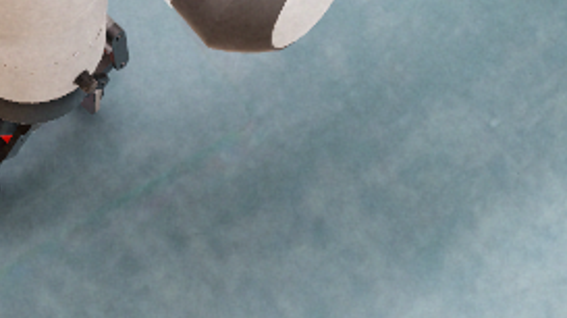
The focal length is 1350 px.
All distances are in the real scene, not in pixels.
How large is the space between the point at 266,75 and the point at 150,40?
0.090 meters

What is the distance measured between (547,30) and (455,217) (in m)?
0.178

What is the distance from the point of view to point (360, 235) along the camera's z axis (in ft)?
3.115

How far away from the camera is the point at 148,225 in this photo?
933 mm

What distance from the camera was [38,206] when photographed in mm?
929

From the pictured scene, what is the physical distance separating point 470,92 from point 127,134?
25.7 cm

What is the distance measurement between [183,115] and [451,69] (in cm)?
20.6

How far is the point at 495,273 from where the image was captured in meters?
0.950

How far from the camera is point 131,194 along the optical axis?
0.941 meters

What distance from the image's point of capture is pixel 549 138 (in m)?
0.999

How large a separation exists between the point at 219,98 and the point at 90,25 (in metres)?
0.252

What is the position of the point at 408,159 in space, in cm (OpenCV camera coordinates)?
(9.0, 0.0, 97.8)

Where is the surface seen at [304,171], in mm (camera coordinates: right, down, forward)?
(15, 9, 964)

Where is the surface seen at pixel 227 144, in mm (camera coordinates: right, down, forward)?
(-40, -10, 966)

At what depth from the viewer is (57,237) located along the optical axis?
3.024 feet

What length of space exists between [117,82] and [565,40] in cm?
34.4

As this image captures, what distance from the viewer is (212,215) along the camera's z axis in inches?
37.10

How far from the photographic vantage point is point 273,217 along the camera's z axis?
37.29 inches
